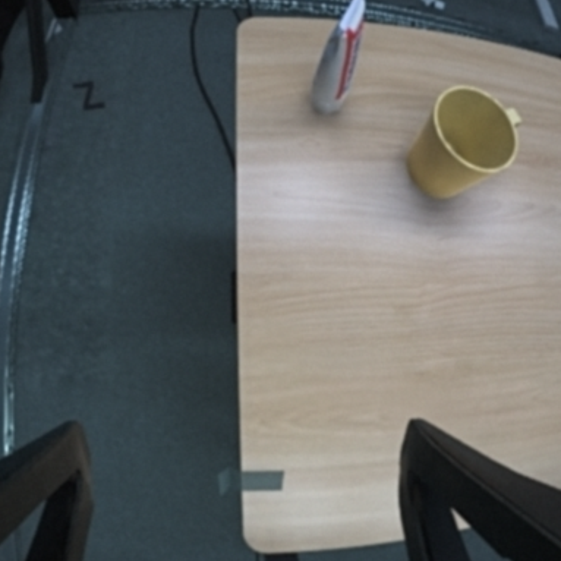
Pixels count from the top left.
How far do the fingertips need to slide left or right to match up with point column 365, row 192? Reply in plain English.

The side offset from the fingertips to point column 365, row 192 works out to 12.4 cm to the right.

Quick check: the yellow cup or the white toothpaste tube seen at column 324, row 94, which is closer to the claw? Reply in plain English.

Looking at the yellow cup and the white toothpaste tube, the one closer to the robot's fingers is the yellow cup.

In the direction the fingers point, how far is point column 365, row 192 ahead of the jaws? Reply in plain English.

Measured along the approach axis, the fingertips are short of point column 365, row 192 by 35.6 cm.

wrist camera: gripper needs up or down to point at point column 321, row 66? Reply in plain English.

Going by the hand-eye camera, the hand must shift toward point column 321, row 66 up.

